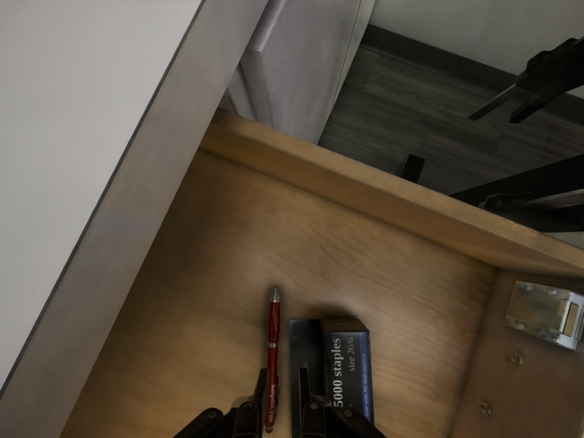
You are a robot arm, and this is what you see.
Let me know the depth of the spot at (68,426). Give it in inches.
8.3 in
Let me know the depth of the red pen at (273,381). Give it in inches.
7.9 in
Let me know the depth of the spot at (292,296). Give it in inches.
8.7 in
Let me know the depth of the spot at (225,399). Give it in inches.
8.3 in
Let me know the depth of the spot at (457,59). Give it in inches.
36.3 in
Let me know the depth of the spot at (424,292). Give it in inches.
8.6 in
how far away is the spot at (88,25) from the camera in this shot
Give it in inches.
3.2 in
